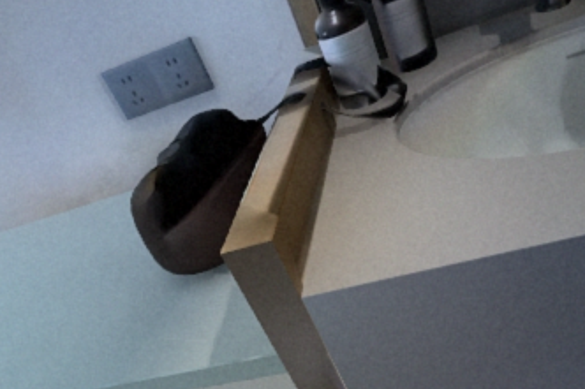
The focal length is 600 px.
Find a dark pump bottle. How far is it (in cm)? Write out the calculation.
Pixel: (337, 46)
Edge pixels: (335, 9), (367, 105)
Apparent size = sqrt((367 - 335)^2 + (105 - 9)^2) = 101 px
Real size ≈ 11.4 cm
Depth = focal length * real size / apparent size = 600 * 11.4 / 101 = 67.7 cm
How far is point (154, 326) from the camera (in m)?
0.701
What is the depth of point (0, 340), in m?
0.825
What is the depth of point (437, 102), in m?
0.720
